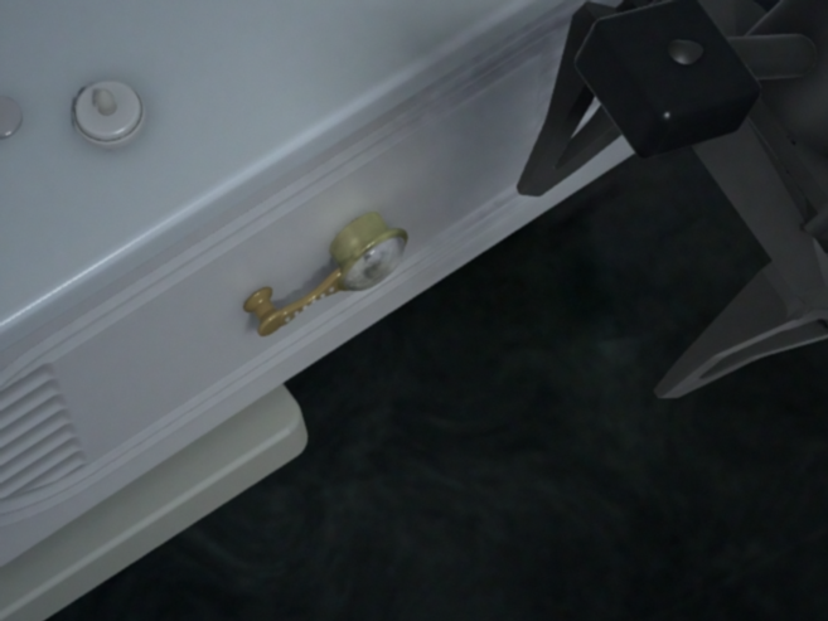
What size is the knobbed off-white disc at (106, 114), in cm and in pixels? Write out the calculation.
True size: about 3.0 cm
Edge pixels: (76, 130), (140, 98)
Apparent size = sqrt((140 - 76)^2 + (130 - 98)^2) = 72 px
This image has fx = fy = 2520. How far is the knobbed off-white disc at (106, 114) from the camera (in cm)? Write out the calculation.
Depth = focal length * true size / apparent size = 2520 * 3.0 / 72 = 105.0 cm
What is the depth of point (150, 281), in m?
1.149
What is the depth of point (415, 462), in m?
1.482
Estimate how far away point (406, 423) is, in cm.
149.2
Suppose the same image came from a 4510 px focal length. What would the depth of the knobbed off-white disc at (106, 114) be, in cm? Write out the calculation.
Depth = focal length * true size / apparent size = 4510 * 3.0 / 72 = 187.9 cm
